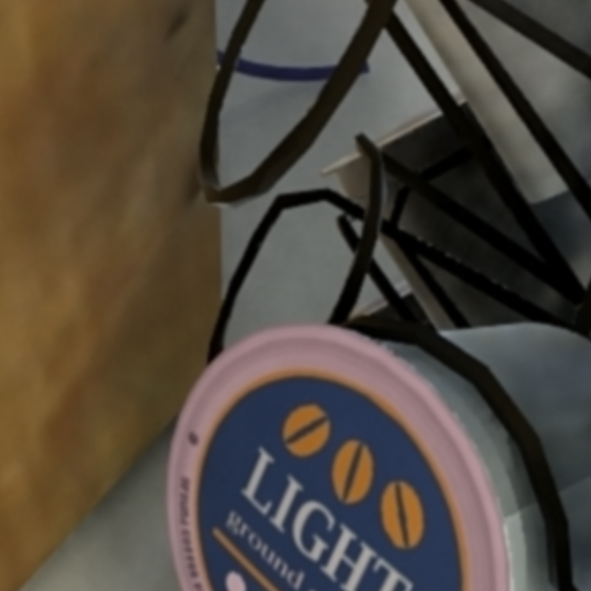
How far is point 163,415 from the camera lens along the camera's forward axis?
49.0cm

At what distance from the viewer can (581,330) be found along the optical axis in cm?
22.8

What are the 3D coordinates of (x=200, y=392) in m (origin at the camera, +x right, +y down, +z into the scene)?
(-0.011, 0.011, 0.177)

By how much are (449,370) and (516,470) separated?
14 mm

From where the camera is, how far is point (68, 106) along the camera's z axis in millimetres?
334

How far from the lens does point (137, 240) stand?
40.1 centimetres

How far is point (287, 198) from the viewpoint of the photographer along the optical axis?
24.5 centimetres

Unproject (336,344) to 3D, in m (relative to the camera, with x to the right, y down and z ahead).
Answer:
(0.004, 0.005, 0.162)

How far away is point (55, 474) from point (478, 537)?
0.302 meters

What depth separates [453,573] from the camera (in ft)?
0.508

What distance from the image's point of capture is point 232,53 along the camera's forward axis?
19.8 centimetres

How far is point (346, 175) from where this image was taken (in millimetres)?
271

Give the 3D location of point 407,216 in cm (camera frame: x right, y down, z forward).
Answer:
(1.9, -1.4, 26.5)

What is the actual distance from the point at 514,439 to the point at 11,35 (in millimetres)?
175

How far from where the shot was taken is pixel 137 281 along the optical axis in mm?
415
